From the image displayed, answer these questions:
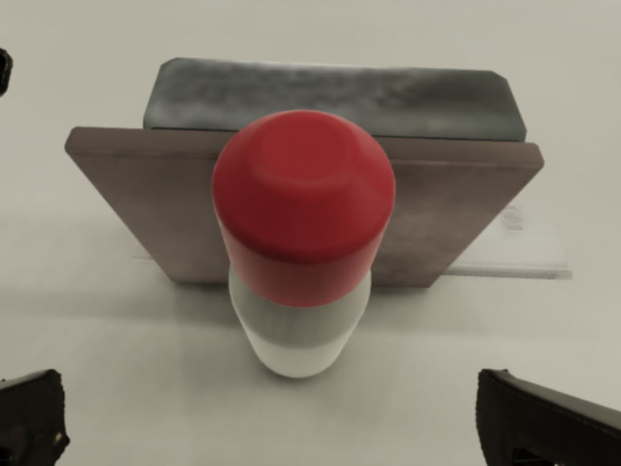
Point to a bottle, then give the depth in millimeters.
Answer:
(308, 254), 80 millimeters

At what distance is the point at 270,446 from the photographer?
195mm

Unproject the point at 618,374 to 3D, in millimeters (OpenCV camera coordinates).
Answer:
(192, 88, 222)

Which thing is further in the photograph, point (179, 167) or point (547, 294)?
point (547, 294)

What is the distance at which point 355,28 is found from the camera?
391mm

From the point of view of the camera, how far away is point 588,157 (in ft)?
1.020

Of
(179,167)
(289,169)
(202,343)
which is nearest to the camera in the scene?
(289,169)

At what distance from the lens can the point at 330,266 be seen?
0.084 m

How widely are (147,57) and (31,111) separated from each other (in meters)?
0.115

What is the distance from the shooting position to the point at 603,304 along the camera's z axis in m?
0.244

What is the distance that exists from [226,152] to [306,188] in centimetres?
2.7

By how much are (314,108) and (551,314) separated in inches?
8.49

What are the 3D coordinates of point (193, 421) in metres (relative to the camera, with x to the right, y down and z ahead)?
(-0.066, 0.106, 0.200)

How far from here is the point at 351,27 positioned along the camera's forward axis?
0.392m

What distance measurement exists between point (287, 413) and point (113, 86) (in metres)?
0.321

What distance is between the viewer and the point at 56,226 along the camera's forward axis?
0.256 metres

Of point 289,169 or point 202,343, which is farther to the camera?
point 202,343

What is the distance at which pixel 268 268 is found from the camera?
0.087m
